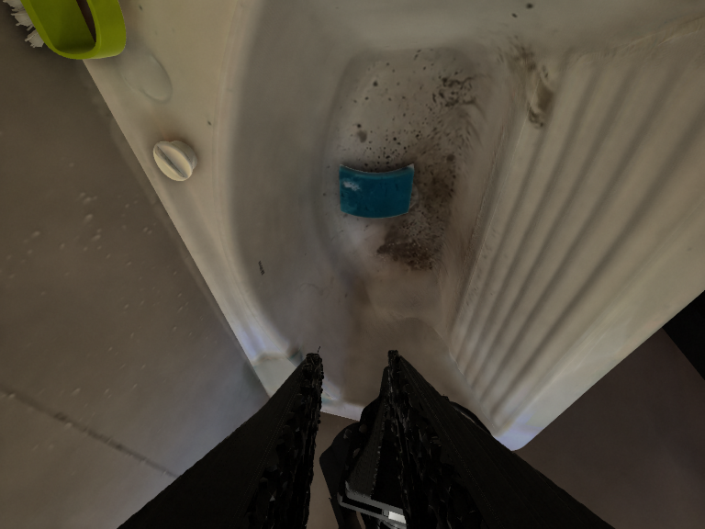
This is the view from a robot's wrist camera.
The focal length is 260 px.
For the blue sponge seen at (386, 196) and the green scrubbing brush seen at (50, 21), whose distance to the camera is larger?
blue sponge
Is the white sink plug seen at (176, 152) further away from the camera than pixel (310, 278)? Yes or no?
No.
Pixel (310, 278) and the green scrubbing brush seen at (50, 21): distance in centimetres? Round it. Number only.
33
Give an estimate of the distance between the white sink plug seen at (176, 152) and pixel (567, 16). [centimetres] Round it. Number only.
26
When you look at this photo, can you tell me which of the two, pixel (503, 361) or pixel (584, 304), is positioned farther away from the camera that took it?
pixel (503, 361)
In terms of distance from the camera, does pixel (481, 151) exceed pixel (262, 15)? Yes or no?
Yes.
